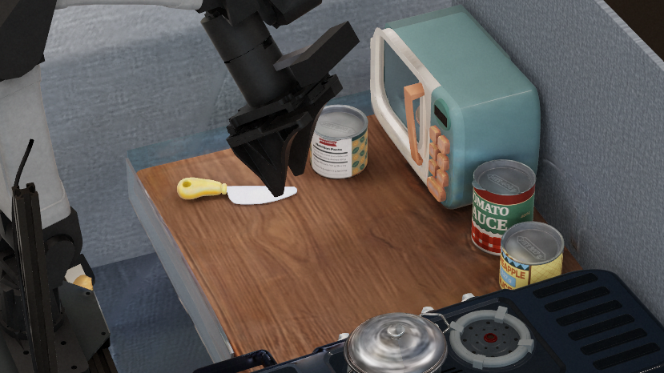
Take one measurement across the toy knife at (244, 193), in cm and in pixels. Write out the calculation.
Actual span ≈ 12.2 cm
Edge pixels: (177, 187), (286, 197)
Span in pixels = √((286 − 177)² + (197 − 187)²) = 109 px
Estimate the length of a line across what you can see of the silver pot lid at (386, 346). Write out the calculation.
Actual span ≈ 9.4 cm
Edge pixels: (346, 346), (445, 346)
Span in pixels = 445 − 346 = 99 px
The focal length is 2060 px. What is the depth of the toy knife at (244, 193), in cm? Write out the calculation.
Depth = focal length × actual span ÷ span in pixels = 2060 × 12.2 ÷ 109 = 230.6 cm
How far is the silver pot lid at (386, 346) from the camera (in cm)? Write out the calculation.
Depth = focal length × actual span ÷ span in pixels = 2060 × 9.4 ÷ 99 = 195.6 cm
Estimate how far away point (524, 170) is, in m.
2.19
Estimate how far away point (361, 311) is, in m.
2.13
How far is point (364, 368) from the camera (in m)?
1.94
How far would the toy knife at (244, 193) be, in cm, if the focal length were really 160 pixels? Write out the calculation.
Depth = focal length × actual span ÷ span in pixels = 160 × 12.2 ÷ 109 = 17.9 cm
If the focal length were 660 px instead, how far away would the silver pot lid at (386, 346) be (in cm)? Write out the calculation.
Depth = focal length × actual span ÷ span in pixels = 660 × 9.4 ÷ 99 = 62.7 cm
